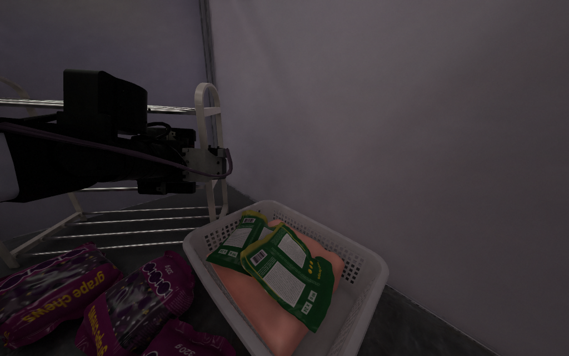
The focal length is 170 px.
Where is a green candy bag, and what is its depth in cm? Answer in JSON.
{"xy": [298, 286], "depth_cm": 28.3}
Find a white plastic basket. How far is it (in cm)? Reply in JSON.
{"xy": [344, 335], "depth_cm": 24.5}
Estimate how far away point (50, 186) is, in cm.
13.5
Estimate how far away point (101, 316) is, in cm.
25.9
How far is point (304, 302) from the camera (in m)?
0.267
